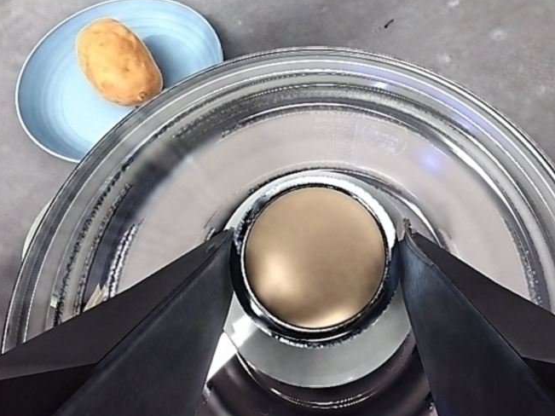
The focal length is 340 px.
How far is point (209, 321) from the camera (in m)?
0.078
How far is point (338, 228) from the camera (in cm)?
8.8
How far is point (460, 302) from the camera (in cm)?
6.0
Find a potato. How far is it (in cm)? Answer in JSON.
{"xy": [129, 60], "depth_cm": 30.0}
